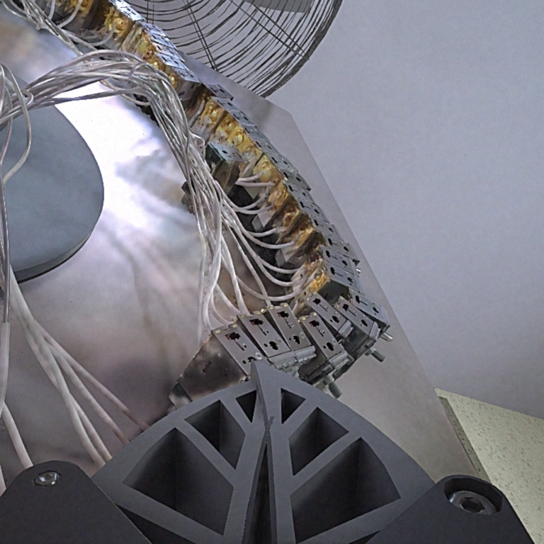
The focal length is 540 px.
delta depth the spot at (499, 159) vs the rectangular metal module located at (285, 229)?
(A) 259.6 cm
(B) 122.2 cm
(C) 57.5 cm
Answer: B
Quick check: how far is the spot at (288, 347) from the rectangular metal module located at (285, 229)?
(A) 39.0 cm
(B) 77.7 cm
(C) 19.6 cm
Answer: C
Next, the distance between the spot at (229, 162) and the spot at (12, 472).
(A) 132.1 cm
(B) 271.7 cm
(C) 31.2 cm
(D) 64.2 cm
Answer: C
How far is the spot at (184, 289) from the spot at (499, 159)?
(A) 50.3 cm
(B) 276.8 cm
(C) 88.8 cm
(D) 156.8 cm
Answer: D
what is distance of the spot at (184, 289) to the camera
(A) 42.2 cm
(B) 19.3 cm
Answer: A
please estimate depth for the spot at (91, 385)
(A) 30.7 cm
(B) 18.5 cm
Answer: A
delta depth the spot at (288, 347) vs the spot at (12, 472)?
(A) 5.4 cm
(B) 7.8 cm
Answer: B
